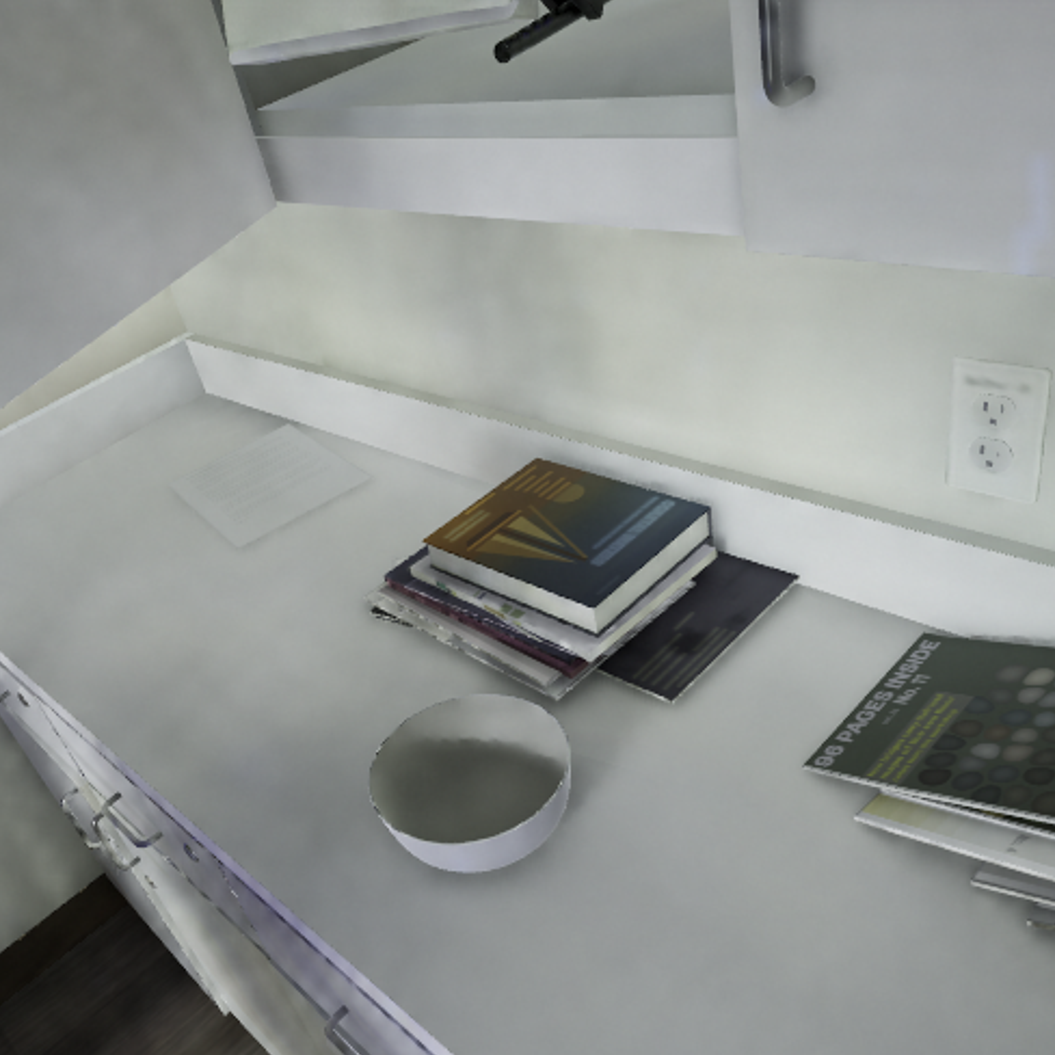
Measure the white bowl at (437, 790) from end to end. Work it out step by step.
Actual size ≈ 17.4 cm
Endpoints: (368, 782), (570, 782)
Size in pixels = 570 - 368 = 202 px
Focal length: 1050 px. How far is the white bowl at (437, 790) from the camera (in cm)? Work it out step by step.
Depth = focal length · actual size / size in pixels = 1050 · 17.4 / 202 = 90.4 cm
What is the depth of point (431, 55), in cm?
79.2
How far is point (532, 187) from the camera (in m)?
0.63
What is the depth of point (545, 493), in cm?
115.8
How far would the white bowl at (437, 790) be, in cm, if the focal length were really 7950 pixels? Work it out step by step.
Depth = focal length · actual size / size in pixels = 7950 · 17.4 / 202 = 684.8 cm
